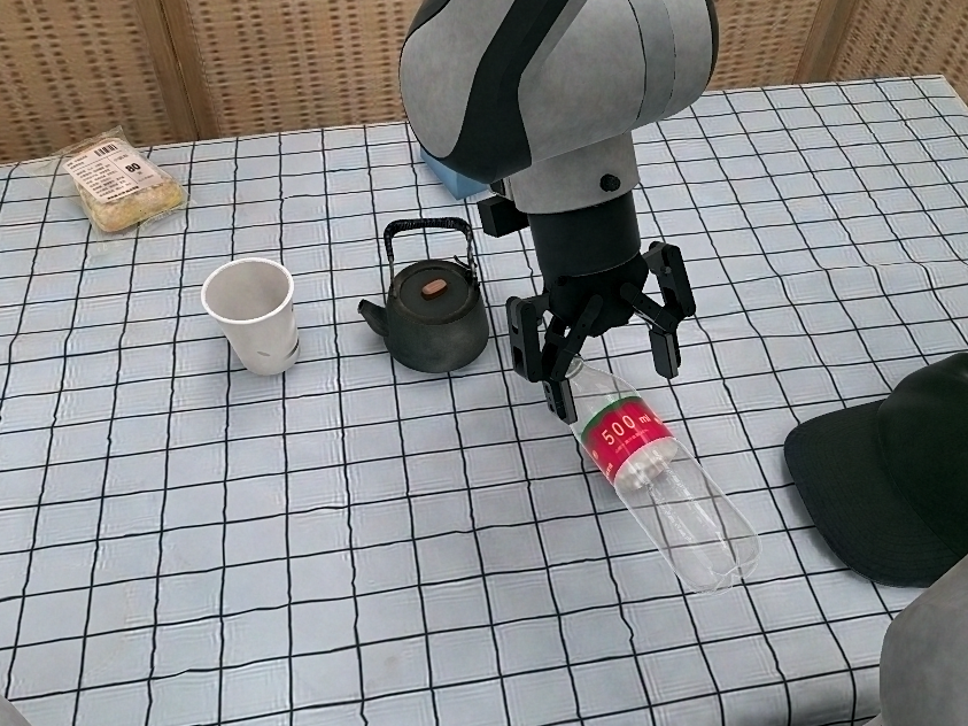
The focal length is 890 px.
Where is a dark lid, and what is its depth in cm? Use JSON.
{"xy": [447, 286], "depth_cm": 77.1}
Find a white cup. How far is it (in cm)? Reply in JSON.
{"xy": [266, 306], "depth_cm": 78.8}
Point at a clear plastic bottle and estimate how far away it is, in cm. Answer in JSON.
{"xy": [721, 542], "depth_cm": 61.0}
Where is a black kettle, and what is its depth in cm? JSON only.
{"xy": [405, 337], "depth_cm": 76.3}
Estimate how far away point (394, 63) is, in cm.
126.8
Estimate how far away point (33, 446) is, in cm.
73.0
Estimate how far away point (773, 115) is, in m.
1.033
